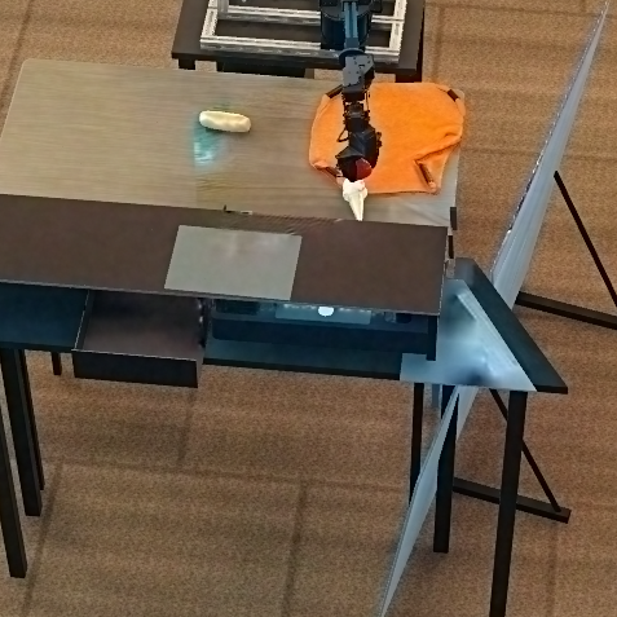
Question: I need the actual distance from the spot at (x=243, y=139) to the spot at (x=83, y=133), not the on-screen one.
A) 0.7 metres
B) 0.3 metres
C) 0.4 metres
D) 0.2 metres
Answer: B

Question: Tell me the distance from the camera to the spot at (x=426, y=292).
A) 2.6 metres
B) 3.7 metres
Answer: B

Question: Of the spot at (x=479, y=154) and the spot at (x=76, y=110), which one is farther from the camera?
A) the spot at (x=76, y=110)
B) the spot at (x=479, y=154)
Answer: B

Question: please estimate depth for the spot at (x=83, y=133)
A) 2.0 metres
B) 4.2 metres
Answer: B

